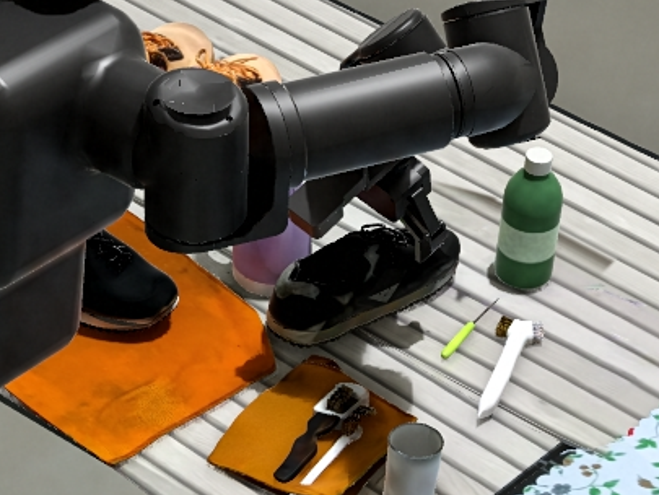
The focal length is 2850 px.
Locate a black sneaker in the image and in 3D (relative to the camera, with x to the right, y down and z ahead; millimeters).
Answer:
[357,289], at (29, 43, 2958)

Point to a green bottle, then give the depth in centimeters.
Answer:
(537, 199), 300.7 centimeters

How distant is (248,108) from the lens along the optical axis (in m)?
2.34

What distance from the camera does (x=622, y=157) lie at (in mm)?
3284

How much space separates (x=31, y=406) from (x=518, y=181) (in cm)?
56.7

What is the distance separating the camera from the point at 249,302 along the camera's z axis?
9.955 feet

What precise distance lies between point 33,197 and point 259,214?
0.619 ft

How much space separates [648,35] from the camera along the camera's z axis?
429.6 cm

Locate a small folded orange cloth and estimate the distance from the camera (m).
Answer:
(261, 420), 2.871 m

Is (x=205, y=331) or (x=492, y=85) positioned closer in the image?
(x=492, y=85)

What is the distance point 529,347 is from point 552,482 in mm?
211

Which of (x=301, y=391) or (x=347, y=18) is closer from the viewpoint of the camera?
(x=301, y=391)

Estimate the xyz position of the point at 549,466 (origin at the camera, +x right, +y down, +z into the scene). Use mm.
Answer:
(221, 220, 2857)

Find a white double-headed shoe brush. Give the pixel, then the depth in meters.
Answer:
[497, 386], 2.927 meters

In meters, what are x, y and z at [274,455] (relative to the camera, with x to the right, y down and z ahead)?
(-0.055, 0.206, 2.833)

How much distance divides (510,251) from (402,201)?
20.4 centimetres

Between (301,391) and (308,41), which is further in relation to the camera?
(308,41)

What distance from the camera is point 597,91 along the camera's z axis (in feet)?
14.46

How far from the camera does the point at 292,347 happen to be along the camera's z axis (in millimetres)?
2981

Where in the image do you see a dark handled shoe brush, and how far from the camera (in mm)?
[298, 456], 2819 mm

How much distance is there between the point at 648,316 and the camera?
3059mm

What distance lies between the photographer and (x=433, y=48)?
272.2cm
